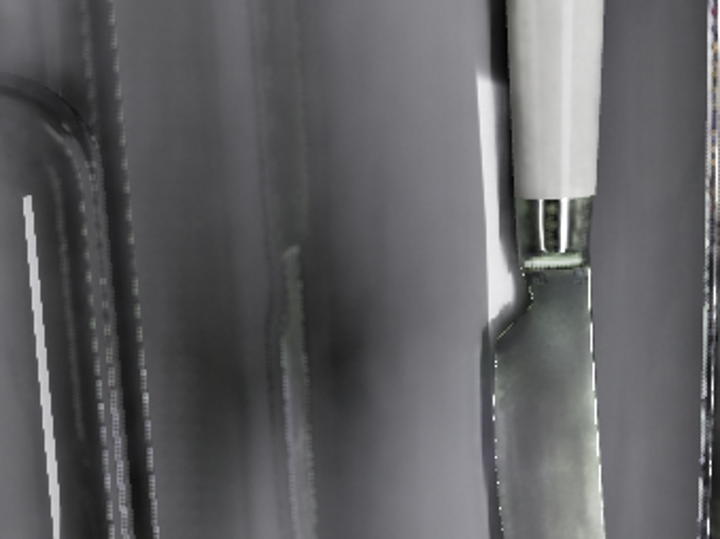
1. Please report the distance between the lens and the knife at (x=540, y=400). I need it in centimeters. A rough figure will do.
25 cm or so.
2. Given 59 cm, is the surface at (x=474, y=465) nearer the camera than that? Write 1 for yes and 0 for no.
1
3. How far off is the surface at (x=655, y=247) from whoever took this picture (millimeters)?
249 mm from the camera.
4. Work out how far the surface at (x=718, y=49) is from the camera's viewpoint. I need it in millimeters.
About 142 mm.
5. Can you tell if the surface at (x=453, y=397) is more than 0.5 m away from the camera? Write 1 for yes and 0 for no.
0
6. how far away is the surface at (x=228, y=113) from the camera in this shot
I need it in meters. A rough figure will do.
0.21 m from the camera.
